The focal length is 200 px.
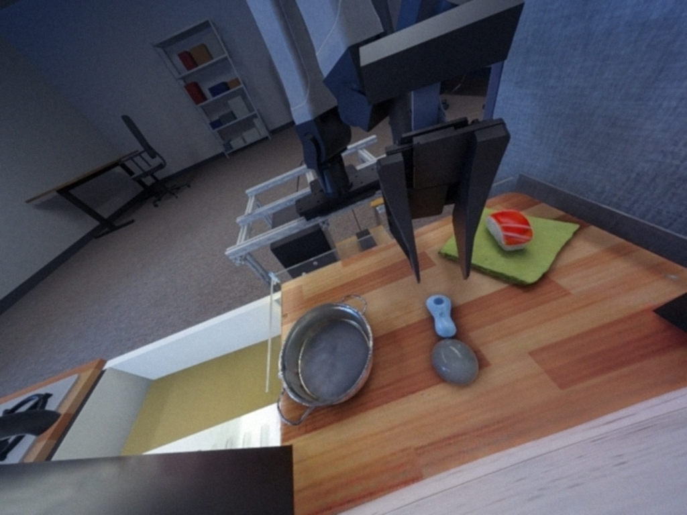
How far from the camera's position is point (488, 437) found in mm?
146

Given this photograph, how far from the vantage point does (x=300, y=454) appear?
17.2 cm

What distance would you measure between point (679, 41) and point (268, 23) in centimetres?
39.7

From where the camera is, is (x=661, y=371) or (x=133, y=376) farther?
(x=133, y=376)

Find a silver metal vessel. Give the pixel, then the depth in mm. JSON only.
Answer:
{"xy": [335, 373], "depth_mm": 206}

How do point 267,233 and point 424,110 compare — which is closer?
point 424,110

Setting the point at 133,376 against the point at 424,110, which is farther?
the point at 133,376

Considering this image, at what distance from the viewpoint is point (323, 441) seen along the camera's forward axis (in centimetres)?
17.3

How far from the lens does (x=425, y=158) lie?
6.49 inches

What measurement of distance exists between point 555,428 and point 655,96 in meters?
0.297

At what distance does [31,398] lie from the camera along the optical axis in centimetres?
31.0

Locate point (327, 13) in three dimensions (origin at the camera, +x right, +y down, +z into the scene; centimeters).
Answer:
(-1.6, -24.2, 20.1)

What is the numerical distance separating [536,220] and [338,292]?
26.3 cm

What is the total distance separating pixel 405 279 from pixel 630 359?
0.178 metres

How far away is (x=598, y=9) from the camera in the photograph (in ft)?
0.638

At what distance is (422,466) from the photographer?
0.146 meters

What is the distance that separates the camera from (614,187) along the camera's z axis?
0.227 metres

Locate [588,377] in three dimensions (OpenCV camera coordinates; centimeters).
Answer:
(18.2, 8.9, 15.1)
